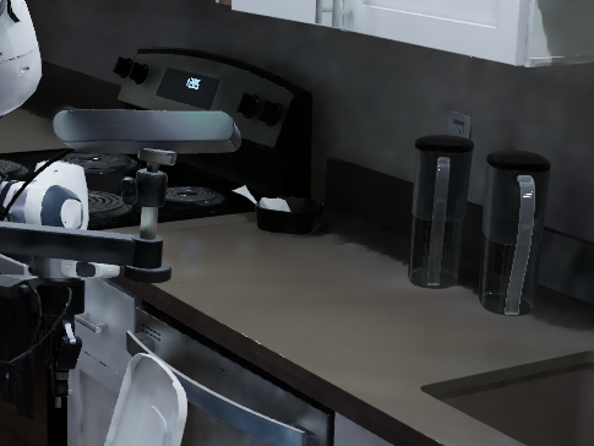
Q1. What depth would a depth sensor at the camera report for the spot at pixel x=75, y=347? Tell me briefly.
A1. The spot at pixel x=75, y=347 sits 2.09 metres from the camera.

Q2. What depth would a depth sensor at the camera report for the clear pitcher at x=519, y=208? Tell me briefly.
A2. The clear pitcher at x=519, y=208 sits 2.29 metres from the camera.

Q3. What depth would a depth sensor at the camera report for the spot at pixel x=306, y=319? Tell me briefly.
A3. The spot at pixel x=306, y=319 sits 2.29 metres from the camera.

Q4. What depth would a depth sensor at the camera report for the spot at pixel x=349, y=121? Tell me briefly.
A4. The spot at pixel x=349, y=121 sits 3.04 metres from the camera.

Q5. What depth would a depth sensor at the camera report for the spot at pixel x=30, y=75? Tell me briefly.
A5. The spot at pixel x=30, y=75 sits 1.92 metres from the camera.

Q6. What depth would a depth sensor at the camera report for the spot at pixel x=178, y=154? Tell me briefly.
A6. The spot at pixel x=178, y=154 sits 3.43 metres from the camera.

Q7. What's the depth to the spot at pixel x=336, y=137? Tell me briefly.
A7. The estimated depth of the spot at pixel x=336, y=137 from the camera is 3.09 metres.

